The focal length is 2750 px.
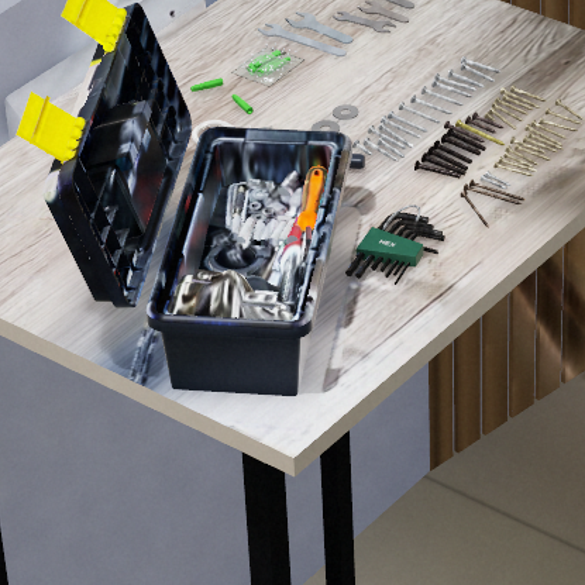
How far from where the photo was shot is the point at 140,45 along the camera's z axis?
2097mm

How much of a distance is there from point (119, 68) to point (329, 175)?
0.179 m

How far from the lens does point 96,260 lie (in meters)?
1.926

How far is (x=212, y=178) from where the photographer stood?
2.114m

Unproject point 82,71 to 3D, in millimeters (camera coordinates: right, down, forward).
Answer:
(-179, -189, 2342)

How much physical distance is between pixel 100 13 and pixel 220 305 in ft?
0.806

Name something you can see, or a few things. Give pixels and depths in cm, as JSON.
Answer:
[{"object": "black tool case", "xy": [100, 182], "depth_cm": 197.6}]

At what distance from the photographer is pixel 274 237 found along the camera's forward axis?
2080 mm

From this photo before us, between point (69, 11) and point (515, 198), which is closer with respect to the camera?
point (69, 11)

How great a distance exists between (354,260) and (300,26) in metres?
0.359

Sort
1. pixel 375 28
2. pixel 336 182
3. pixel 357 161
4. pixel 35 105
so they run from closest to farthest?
1. pixel 35 105
2. pixel 336 182
3. pixel 357 161
4. pixel 375 28

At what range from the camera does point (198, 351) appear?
77.70 inches

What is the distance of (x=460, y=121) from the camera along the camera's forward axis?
2.259 m

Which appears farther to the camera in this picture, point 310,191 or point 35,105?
point 310,191

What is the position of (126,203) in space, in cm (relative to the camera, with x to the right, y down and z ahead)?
(-12.0, -6.4, 198.8)

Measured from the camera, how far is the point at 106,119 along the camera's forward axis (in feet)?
6.674

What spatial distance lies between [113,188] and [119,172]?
0.039 feet

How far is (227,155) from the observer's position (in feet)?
7.030
